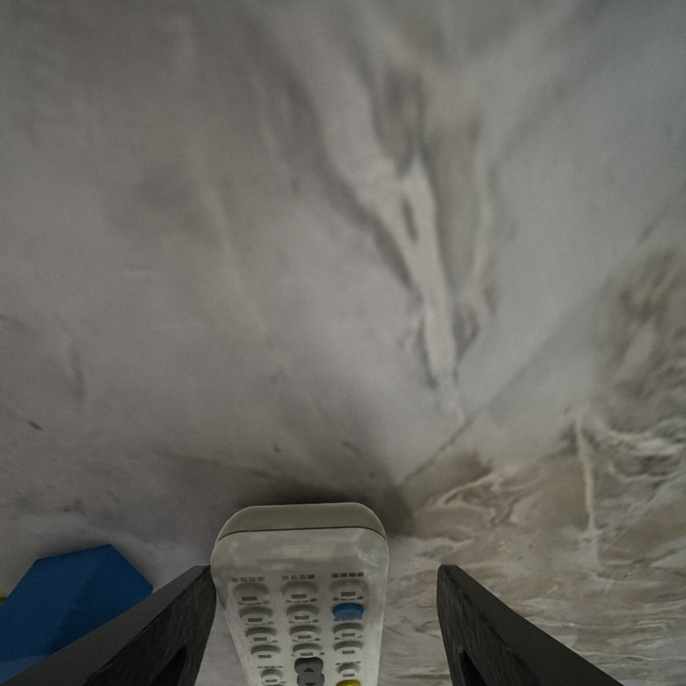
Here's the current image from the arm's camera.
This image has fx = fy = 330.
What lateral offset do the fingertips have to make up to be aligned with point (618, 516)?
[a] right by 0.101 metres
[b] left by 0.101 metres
[a]
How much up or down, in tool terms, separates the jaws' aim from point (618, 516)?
up by 0.012 metres
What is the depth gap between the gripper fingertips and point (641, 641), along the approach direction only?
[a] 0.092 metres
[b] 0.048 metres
[b]
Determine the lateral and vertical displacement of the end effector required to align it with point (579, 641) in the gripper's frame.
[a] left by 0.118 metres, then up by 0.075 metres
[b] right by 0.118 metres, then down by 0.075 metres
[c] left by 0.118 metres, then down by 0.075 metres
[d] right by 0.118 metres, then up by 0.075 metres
[b]
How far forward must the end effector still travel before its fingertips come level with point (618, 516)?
0.015 metres
